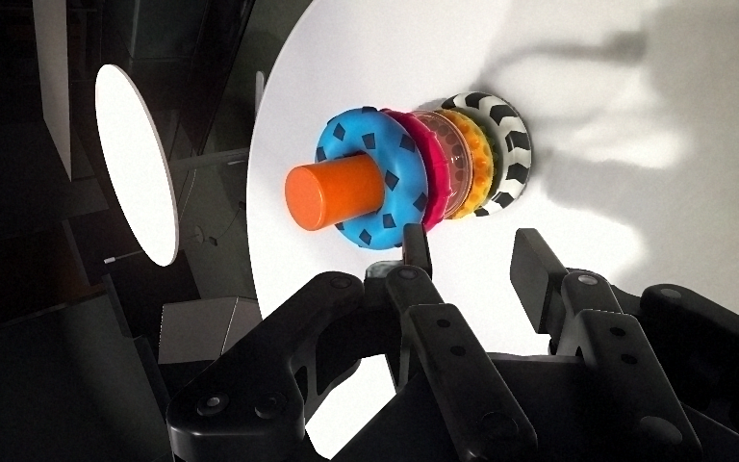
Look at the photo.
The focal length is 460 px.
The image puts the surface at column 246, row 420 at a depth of 7.6 cm.
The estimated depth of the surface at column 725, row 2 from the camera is 25.6 cm.
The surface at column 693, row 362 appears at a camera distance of 11.7 cm.
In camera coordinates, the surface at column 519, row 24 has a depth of 34.5 cm.
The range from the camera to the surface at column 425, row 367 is 8.9 cm.
